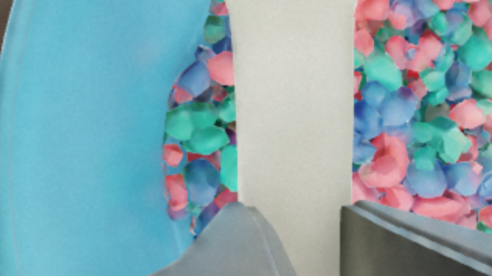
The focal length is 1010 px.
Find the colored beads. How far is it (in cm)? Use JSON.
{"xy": [466, 132], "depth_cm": 20.6}
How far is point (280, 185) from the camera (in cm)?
9.3
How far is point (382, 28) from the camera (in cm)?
20.6
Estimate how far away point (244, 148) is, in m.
0.093
